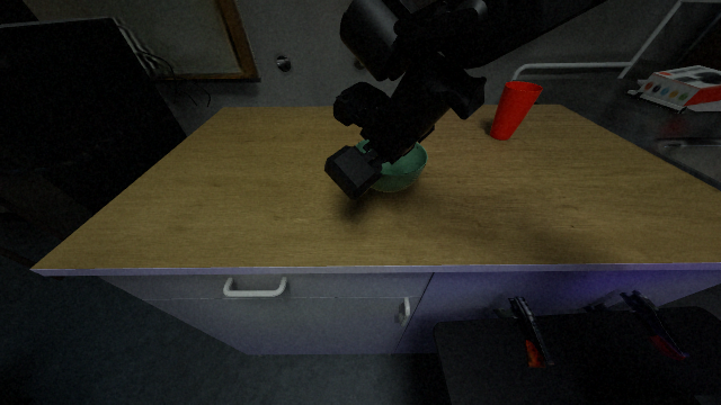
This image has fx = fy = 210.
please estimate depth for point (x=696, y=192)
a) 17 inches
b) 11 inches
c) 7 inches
a
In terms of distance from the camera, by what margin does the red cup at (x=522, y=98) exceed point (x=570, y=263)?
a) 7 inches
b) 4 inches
a
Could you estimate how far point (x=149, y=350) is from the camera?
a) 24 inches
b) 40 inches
b
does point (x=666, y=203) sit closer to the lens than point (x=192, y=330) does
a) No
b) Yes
b
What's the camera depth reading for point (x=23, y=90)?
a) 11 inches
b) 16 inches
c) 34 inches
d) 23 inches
d
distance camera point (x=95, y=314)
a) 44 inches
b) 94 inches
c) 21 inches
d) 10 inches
a
